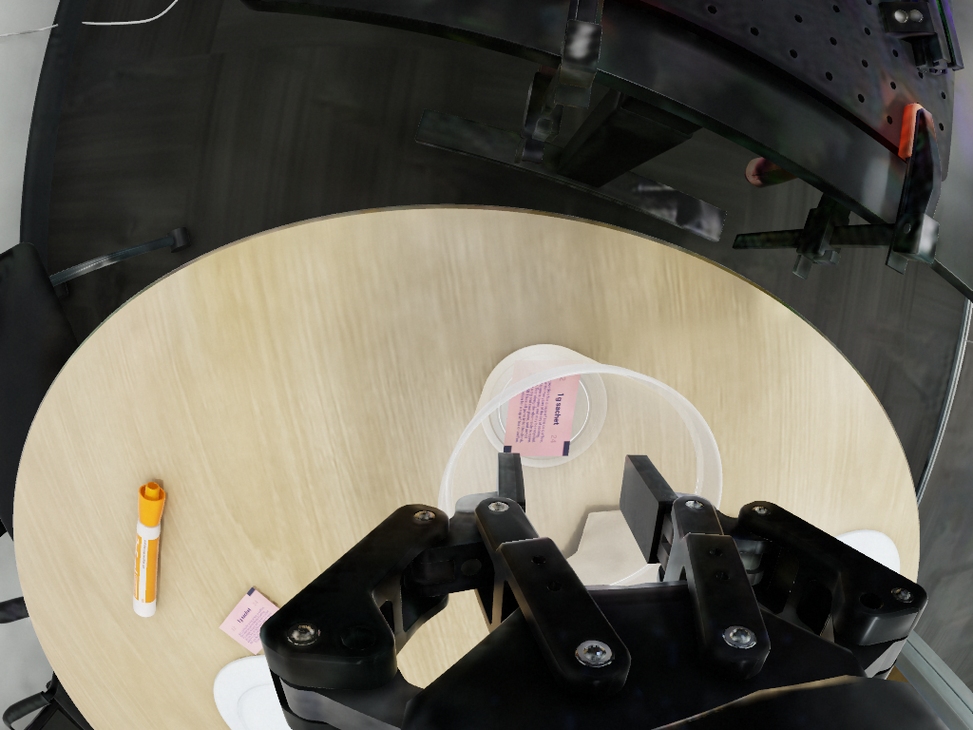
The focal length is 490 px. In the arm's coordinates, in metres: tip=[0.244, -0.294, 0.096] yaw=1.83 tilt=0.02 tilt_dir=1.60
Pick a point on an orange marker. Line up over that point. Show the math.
Orange marker: at (147, 560)
Going straight down, the gripper lands at: (542, 410)
Gap right in the image ≈ -0.254 m
Gap up in the image ≈ -0.116 m
Image right, in the arm's axes = (cos(yaw), sin(yaw)) = (cos(1.83), sin(1.83)) = (-0.256, 0.967)
Image up, in the arm's axes = (-sin(yaw), cos(yaw)) = (-0.967, -0.256)
Move = gap right × image right + gap up × image up = -0.254 × (-0.256, 0.967) + (-0.116) × (-0.967, -0.256) = (0.177, -0.216) m
New position = tip + move = (0.244, -0.294) + (0.177, -0.216) = (0.421, -0.510) m
Length of the move = √(0.177² + (-0.216)²) = 0.279 m
Lined up to begin with (within 0.02 m)? 0.279 ≥ 0.02, so no
